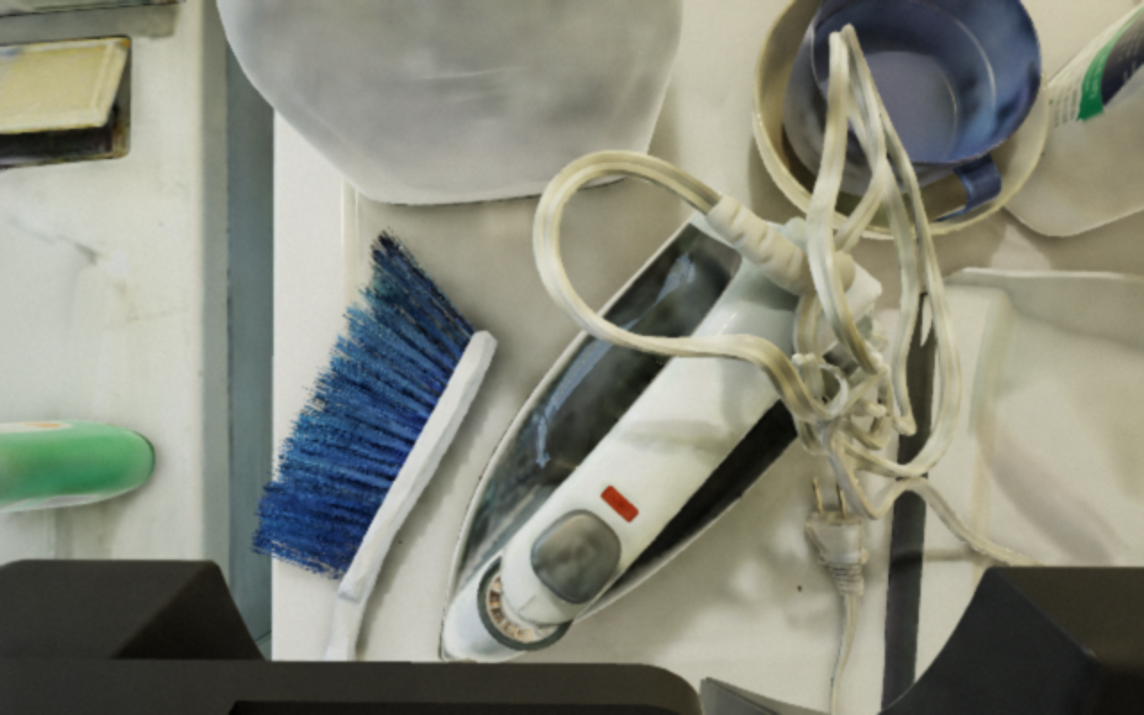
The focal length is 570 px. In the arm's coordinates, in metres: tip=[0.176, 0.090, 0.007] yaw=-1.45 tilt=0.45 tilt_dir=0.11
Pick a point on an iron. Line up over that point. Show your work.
Iron: pixel (694, 435)
Spot straight below the gripper: (580, 591)
Error right in the image ≈ 0.034 m
Error up in the image ≈ 0.063 m
Image right, in the arm's axes = (cos(yaw), sin(yaw)) = (cos(-1.45), sin(-1.45)) = (0.121, -0.993)
Image up, in the arm's axes = (-sin(yaw), cos(yaw)) = (0.993, 0.121)
Move = error right × image right + error up × image up = 0.034 × (0.121, -0.993) + 0.063 × (0.993, 0.121) = (0.067, -0.026) m
Goal = tip + move = (0.176, 0.090) + (0.067, -0.026) = (0.243, 0.064) m
Length of the move = √(0.067² + (-0.026)²) = 0.072 m
Lined up to begin with (within 0.02 m)? 0.072 ≥ 0.02, so no
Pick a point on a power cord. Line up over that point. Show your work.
Power cord: pixel (821, 528)
Spot straight below the gripper: (580, 591)
Error right in the image ≈ 0.120 m
Error up in the image ≈ 0.017 m
Image right, in the arm's axes = (cos(yaw), sin(yaw)) = (cos(-1.45), sin(-1.45)) = (0.121, -0.993)
Image up, in the arm's axes = (-sin(yaw), cos(yaw)) = (0.993, 0.121)
Move = error right × image right + error up × image up = 0.120 × (0.121, -0.993) + 0.017 × (0.993, 0.121) = (0.031, -0.117) m
Goal = tip + move = (0.176, 0.090) + (0.031, -0.117) = (0.207, -0.027) m
Length of the move = √(0.031² + (-0.117)²) = 0.121 m
Lined up to begin with (within 0.02 m)? 0.121 ≥ 0.02, so no
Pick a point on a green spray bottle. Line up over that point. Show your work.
Green spray bottle: pixel (29, 474)
Spot straight below the gripper: (580, 591)
Error right in the image ≈ -0.297 m
Error up in the image ≈ 0.039 m
Image right, in the arm's axes = (cos(yaw), sin(yaw)) = (cos(-1.45), sin(-1.45)) = (0.121, -0.993)
Image up, in the arm's axes = (-sin(yaw), cos(yaw)) = (0.993, 0.121)
Move = error right × image right + error up × image up = -0.297 × (0.121, -0.993) + 0.039 × (0.993, 0.121) = (0.003, 0.300) m
Goal = tip + move = (0.176, 0.090) + (0.003, 0.300) = (0.179, 0.390) m
Length of the move = √(0.003² + 0.300²) = 0.300 m
Lined up to begin with (within 0.02 m)? 0.300 ≥ 0.02, so no
